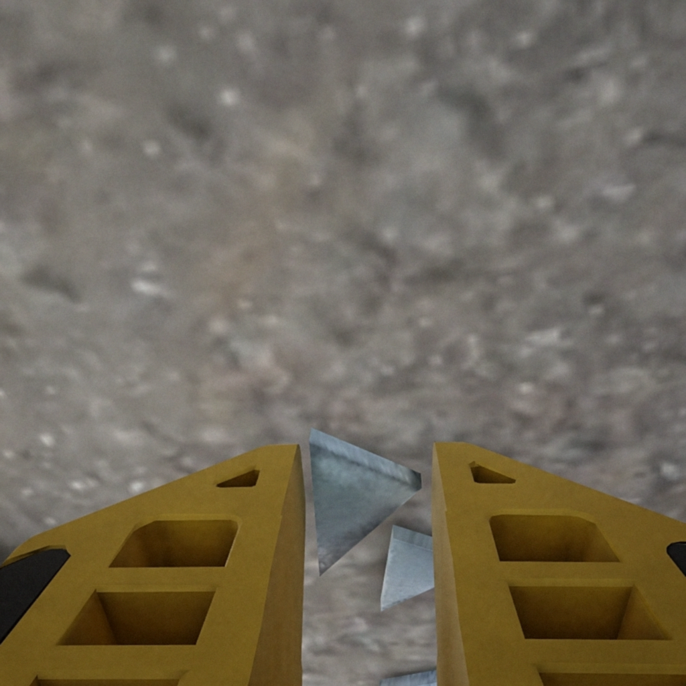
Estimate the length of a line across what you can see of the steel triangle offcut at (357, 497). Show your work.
Real size ≈ 1.4 cm
Edges: (313, 501), (414, 494)
Apparent size = √((414 - 313)² + (501 - 494)²) = 101 px
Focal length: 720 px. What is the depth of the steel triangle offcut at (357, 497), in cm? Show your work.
Depth = focal length × real size / apparent size = 720 × 1.4 / 101 = 10.0 cm
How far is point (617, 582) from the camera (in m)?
0.061
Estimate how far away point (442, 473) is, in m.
0.083
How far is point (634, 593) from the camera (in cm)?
6.0
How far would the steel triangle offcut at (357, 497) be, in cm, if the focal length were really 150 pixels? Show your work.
Depth = focal length × real size / apparent size = 150 × 1.4 / 101 = 2.1 cm
